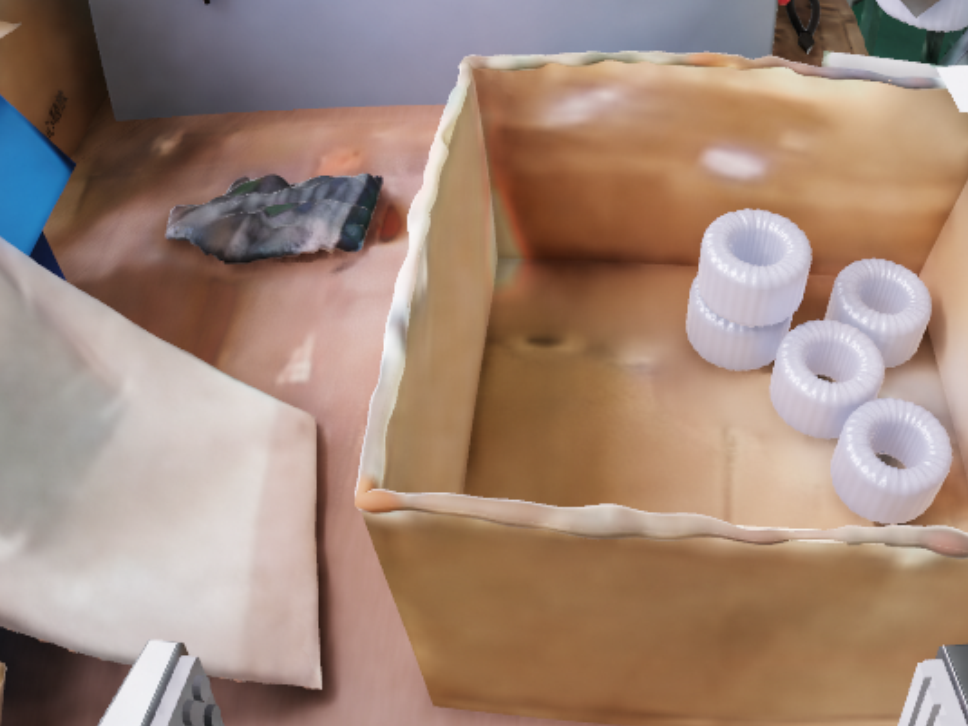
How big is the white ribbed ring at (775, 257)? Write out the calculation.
Physical size ≈ 7.1 cm
Opposite edges: (739, 323), (766, 211)
Size in the image = √((766 - 739)² + (323 - 211)²) = 115 px
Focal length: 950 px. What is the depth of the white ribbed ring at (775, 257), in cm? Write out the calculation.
Distance = focal length × physical size / size in the image = 950 × 7.1 / 115 = 58.7 cm
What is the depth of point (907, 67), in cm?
50.9
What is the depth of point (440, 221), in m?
0.456
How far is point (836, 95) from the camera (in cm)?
51.7
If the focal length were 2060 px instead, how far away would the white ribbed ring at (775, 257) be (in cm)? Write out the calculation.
Distance = focal length × physical size / size in the image = 2060 × 7.1 / 115 = 127.2 cm
